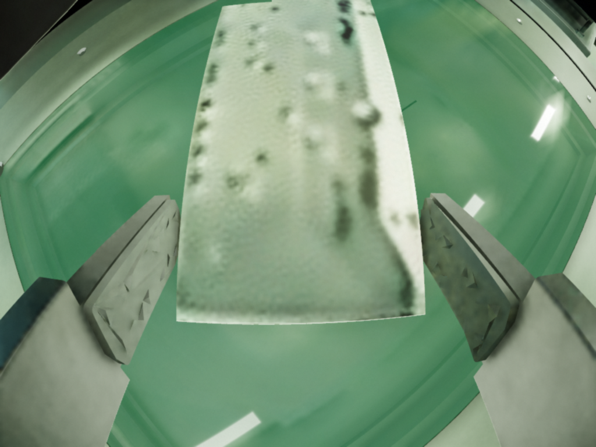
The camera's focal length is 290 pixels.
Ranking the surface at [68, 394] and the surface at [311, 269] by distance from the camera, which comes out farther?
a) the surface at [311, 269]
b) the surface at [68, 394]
a
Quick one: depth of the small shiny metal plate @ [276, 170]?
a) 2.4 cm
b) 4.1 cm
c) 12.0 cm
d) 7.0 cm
d
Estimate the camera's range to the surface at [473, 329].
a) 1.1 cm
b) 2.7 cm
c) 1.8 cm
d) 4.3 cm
d
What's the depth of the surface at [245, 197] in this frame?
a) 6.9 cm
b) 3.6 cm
a
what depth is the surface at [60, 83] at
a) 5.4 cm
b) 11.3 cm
b
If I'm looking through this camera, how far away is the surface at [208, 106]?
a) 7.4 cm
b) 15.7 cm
a
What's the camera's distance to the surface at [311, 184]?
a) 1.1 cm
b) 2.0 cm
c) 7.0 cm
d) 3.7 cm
c
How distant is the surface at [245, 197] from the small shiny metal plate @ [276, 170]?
1.0 cm
